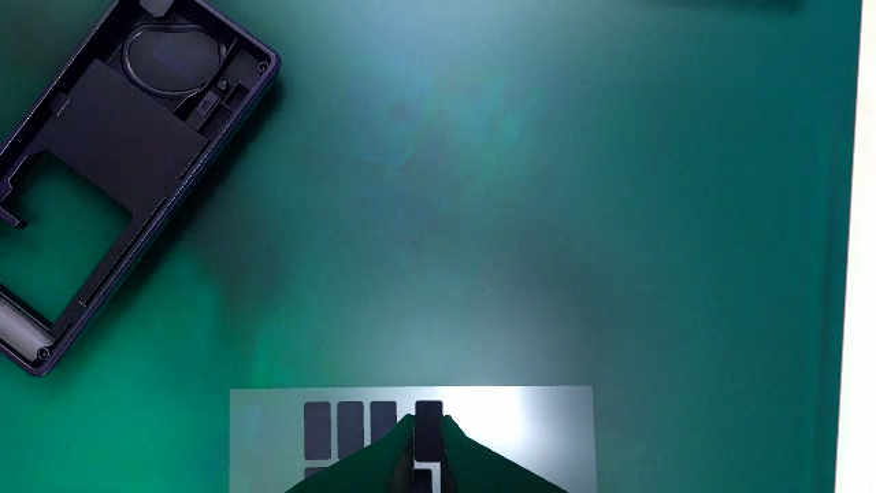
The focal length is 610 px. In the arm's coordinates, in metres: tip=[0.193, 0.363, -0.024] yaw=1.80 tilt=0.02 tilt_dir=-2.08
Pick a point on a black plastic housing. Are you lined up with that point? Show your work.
Black plastic housing: pixel (151, 81)
Where the gripper would land: (430, 451)
Gap right in the picture ≈ -0.092 m
Gap up in the picture ≈ 0.120 m
Picture right, in the arm's axes = (cos(yaw), sin(yaw)) = (cos(1.80), sin(1.80)) = (-0.227, 0.974)
Picture up, in the arm's axes = (-sin(yaw), cos(yaw)) = (-0.974, -0.227)
Move = gap right × picture right + gap up × picture up = -0.092 × (-0.227, 0.974) + 0.120 × (-0.974, -0.227) = (-0.096, -0.117) m
Goal = tip + move = (0.193, 0.363) + (-0.096, -0.117) = (0.097, 0.246) m
Distance to move = √((-0.096)² + (-0.117)²) = 0.151 m
Lined up (within 0.02 m)? 0.151 ≥ 0.02, so no
